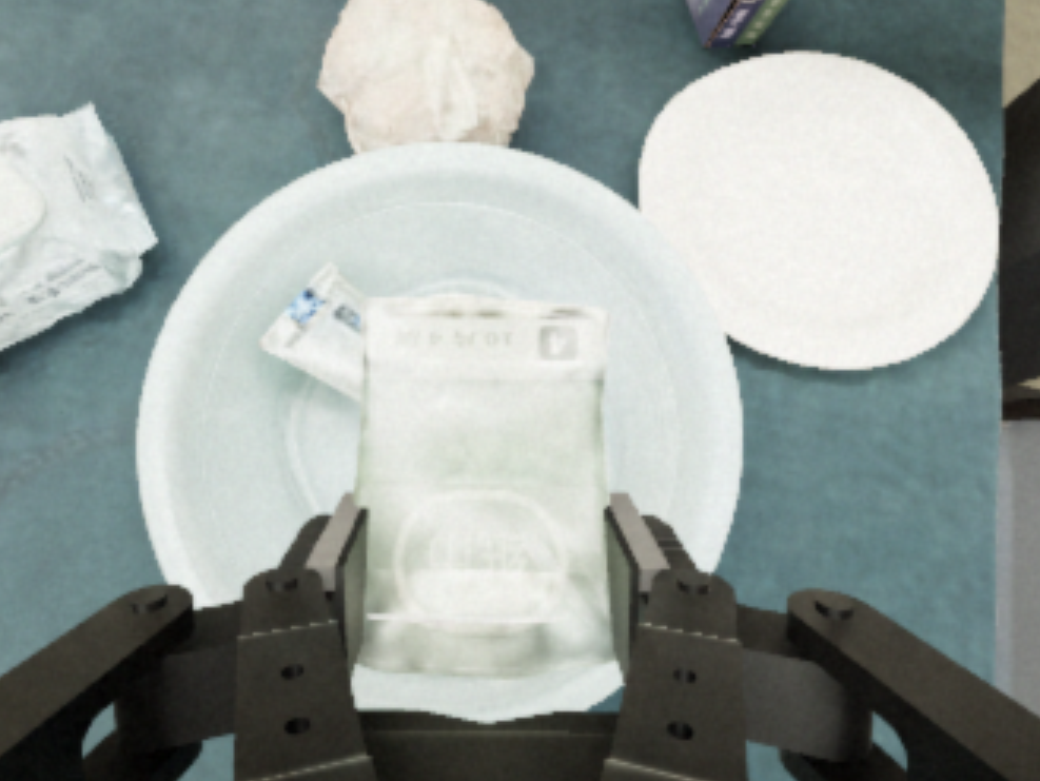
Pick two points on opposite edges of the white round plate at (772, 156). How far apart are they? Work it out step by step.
Real size ≈ 20.5 cm
Opposite edges: (729, 66), (925, 349)
Size in the image = √((925 - 729)² + (349 - 66)²) = 344 px
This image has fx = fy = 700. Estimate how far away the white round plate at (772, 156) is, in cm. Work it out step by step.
Depth = focal length · real size / size in the image = 700 · 20.5 / 344 = 41.7 cm
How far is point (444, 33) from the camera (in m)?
0.367
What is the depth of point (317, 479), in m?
0.381
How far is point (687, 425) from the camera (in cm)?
31.7
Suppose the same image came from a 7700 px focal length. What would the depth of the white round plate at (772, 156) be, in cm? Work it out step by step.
Depth = focal length · real size / size in the image = 7700 · 20.5 / 344 = 458.9 cm
